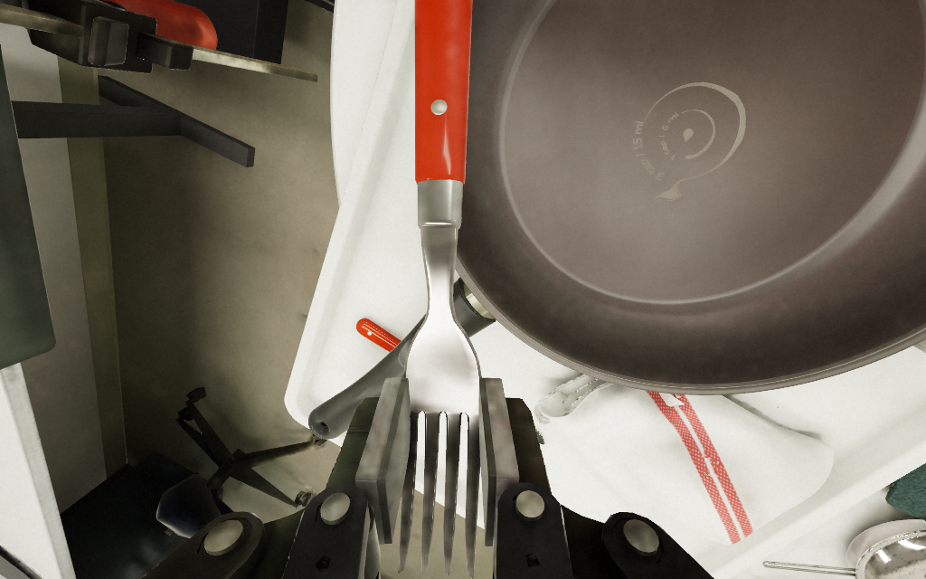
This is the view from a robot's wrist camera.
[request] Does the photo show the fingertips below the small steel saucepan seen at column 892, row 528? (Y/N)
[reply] N.
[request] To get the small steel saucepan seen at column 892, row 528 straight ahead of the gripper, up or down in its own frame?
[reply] For pointing at the small steel saucepan seen at column 892, row 528, the required vertical shift in the gripper's frame is down.
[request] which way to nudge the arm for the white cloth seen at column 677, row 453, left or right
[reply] Right.
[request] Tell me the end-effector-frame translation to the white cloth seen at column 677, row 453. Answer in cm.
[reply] The gripper should go 16.6 cm to the right, 14.4 cm down and 11.5 cm forward.
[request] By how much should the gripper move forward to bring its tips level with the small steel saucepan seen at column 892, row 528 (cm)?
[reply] Roughly 10.6 cm ahead of the tips.
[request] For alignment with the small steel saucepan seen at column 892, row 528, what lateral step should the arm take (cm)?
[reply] That's 34.6 cm to the right.
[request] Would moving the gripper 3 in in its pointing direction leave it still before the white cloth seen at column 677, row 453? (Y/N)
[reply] Y.
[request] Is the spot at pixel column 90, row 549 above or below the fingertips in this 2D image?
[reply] In the 2D image, the spot at pixel column 90, row 549 is below the fingertips.
